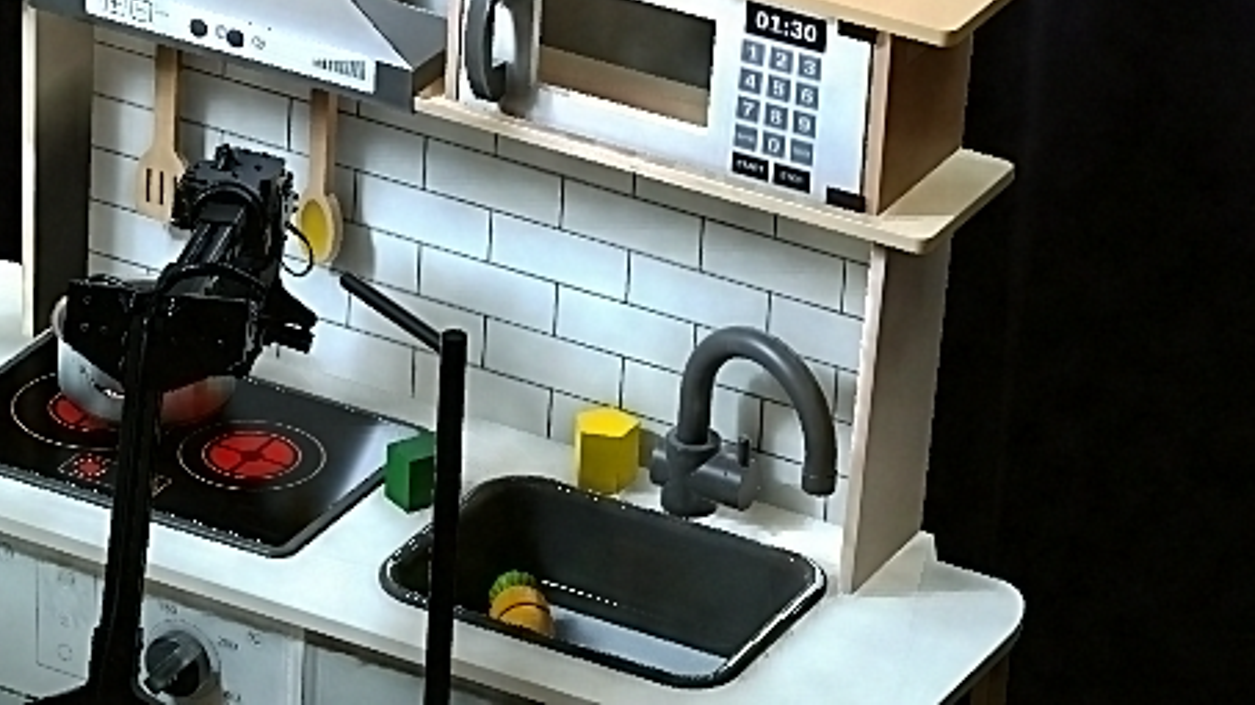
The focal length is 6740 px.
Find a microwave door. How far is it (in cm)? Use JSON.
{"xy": [697, 98], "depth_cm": 400.9}
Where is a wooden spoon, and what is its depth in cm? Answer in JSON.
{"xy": [327, 225], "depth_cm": 424.9}
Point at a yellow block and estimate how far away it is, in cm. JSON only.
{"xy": [598, 471], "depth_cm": 419.3}
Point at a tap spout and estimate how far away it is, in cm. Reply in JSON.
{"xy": [689, 418], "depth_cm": 415.2}
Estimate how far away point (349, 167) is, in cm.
425.8
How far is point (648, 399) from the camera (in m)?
4.21
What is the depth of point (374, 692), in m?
4.05
